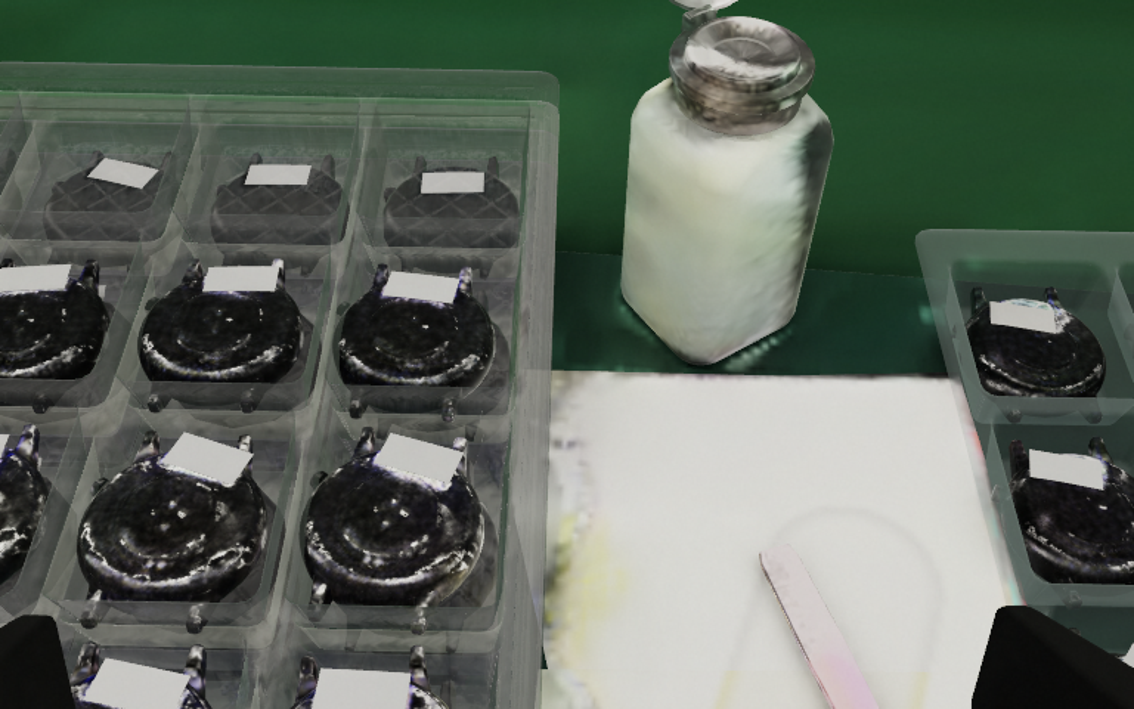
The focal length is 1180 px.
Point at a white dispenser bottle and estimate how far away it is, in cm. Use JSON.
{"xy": [712, 195], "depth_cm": 32.5}
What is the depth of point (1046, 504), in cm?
33.4
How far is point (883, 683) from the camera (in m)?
0.311
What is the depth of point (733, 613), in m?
0.323
